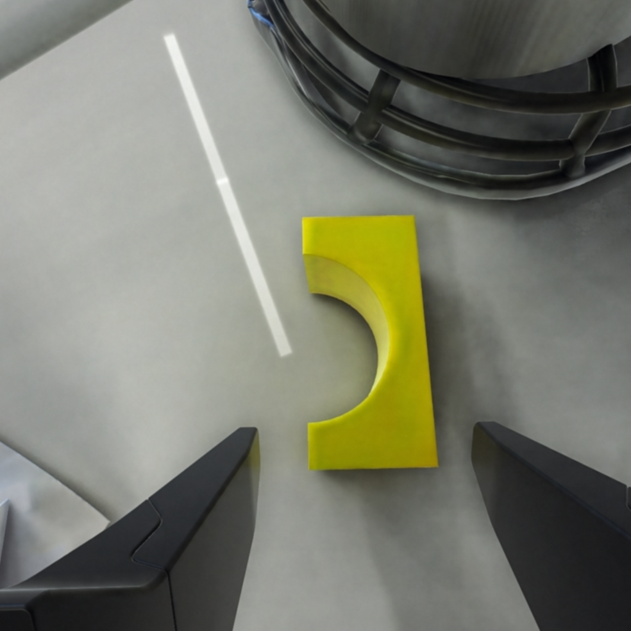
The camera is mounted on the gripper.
Question: Can you tell how far the yellow arch block seen at 361,437 is from the camera? Report lengths in millimetres. Return JSON.
Answer: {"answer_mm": 110}

Question: Determine whether the black paper towel holder seen at 617,143 is positioned at a distance of less than 70 millimeters from the camera. Return JSON.
Answer: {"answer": false}

Question: What distance separates the spot at pixel 465,106 from the camera? Report lengths in millimetres. Return JSON.
Answer: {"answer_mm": 171}

Question: How far is the spot at pixel 399,506 from where the picture was taken? Report lengths in millimetres. Return JSON.
Answer: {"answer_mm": 137}

Question: Of the spot at pixel 313,95 and the spot at pixel 252,602, which has the smaller depth? Return JSON.
Answer: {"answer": "spot at pixel 252,602"}

Question: Estimate, in the real 3D scene, the distance from the yellow arch block seen at 361,437 to the spot at pixel 616,260. Report lengths in millimetres. Return JSON.
Answer: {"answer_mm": 105}

